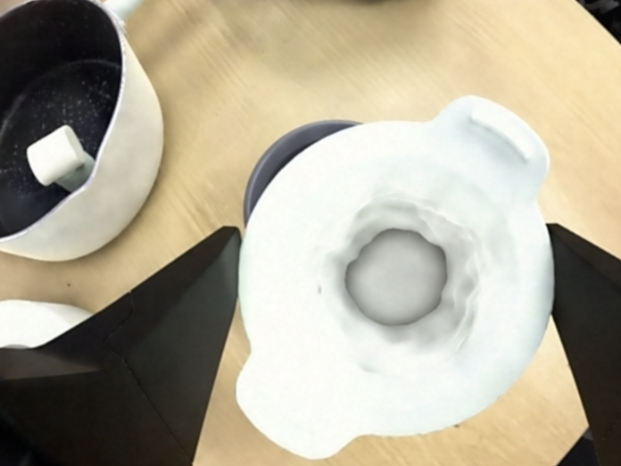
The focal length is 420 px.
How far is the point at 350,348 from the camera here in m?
0.13

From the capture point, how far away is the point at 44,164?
0.695 feet

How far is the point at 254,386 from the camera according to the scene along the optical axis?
93 mm

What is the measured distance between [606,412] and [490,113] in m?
0.07

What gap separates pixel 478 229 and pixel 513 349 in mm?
33

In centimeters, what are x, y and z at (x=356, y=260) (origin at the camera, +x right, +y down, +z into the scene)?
(1.8, 1.1, 16.0)

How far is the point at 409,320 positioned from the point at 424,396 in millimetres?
60

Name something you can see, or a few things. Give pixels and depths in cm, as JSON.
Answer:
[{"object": "white round container", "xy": [440, 212], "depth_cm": 12.4}, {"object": "white saucepan", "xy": [57, 42], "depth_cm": 25.3}, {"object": "marshmallow", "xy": [56, 163], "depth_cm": 21.5}]

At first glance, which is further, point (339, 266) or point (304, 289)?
point (339, 266)

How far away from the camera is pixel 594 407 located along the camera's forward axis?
70 millimetres

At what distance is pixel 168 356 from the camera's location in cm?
6.9

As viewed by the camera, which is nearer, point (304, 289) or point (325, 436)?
point (325, 436)

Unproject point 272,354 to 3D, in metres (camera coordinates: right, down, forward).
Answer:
(-0.010, 0.030, 0.099)

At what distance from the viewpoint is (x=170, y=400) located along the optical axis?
0.231 feet

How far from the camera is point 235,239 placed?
0.326ft

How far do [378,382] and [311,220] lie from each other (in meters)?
0.05

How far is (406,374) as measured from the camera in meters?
0.11

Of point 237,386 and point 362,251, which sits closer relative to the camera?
point 237,386
